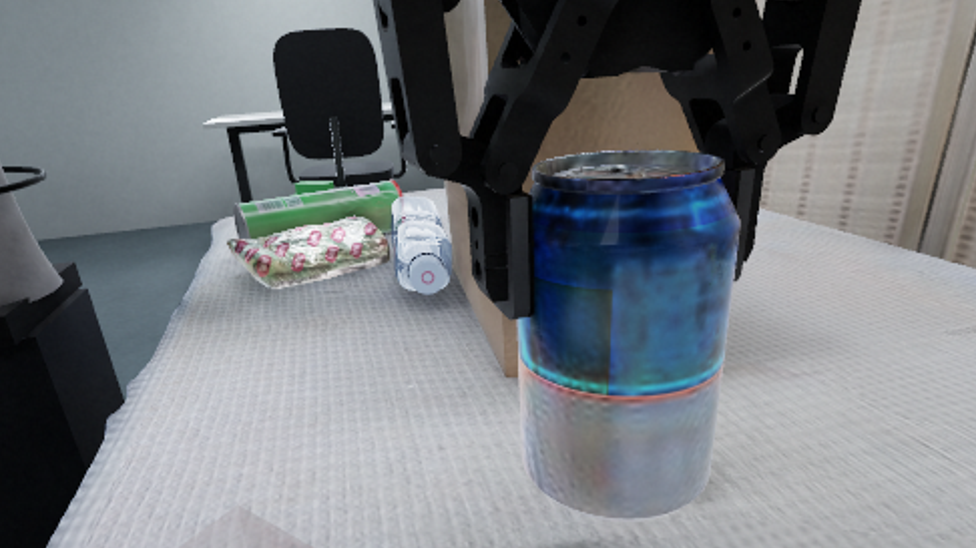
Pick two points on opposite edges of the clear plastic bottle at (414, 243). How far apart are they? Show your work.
Real span ≈ 5.8 cm
Opposite edges: (391, 243), (451, 243)
Apparent span = 451 - 391 = 60 px
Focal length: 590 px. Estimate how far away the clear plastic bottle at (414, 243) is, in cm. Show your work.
Distance from the camera = focal length * real span / apparent span = 590 * 5.8 / 60 = 57.0 cm
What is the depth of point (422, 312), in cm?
52.4
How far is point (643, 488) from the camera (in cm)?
18.4
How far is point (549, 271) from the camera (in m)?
0.17
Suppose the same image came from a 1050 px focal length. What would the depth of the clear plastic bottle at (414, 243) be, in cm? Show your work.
Distance from the camera = focal length * real span / apparent span = 1050 * 5.8 / 60 = 101.5 cm
